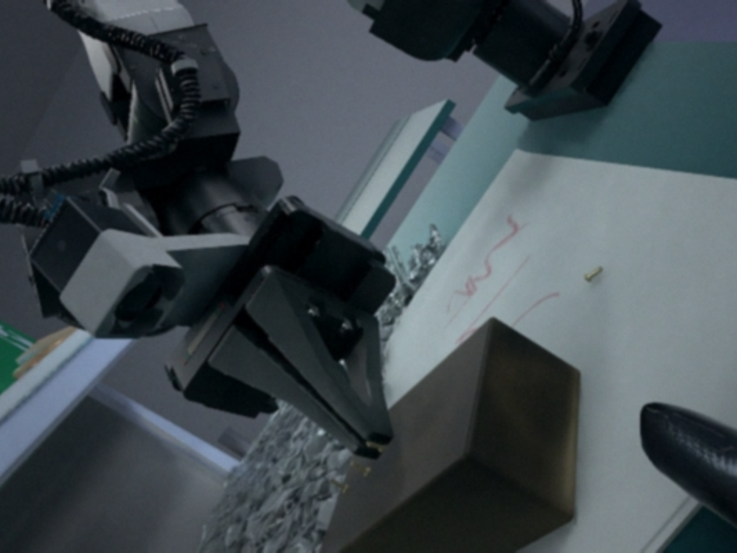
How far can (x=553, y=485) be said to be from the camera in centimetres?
24.0

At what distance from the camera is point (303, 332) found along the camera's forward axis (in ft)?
0.917

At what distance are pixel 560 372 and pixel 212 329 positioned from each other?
0.488ft

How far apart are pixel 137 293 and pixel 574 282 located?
208mm

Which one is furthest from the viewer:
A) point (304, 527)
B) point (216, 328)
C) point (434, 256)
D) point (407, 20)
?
point (434, 256)

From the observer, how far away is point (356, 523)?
0.960ft

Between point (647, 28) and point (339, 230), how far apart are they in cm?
28.4

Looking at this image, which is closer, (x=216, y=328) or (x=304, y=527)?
(x=216, y=328)

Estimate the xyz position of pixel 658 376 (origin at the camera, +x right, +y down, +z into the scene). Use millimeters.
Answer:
(100, 35, 240)

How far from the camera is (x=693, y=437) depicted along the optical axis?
16.4 centimetres

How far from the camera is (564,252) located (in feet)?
1.256

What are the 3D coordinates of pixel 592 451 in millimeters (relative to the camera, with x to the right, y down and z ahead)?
(81, 63, 251)

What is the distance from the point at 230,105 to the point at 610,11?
0.894 feet

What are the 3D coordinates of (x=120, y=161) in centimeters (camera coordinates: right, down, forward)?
(-12.4, -5.8, 35.0)

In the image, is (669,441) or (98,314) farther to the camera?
(98,314)

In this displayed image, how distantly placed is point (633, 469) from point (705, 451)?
0.068 m

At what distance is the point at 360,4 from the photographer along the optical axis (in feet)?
1.707

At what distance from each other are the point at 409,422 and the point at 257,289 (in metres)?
0.087

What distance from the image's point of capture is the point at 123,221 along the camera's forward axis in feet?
0.869

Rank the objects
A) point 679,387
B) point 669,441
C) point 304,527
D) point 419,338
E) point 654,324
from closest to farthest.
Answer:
point 669,441 → point 679,387 → point 654,324 → point 304,527 → point 419,338

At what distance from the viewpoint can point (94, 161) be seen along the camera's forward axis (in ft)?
1.143

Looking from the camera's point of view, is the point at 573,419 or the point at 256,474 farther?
the point at 256,474

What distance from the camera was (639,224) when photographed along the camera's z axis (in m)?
0.319
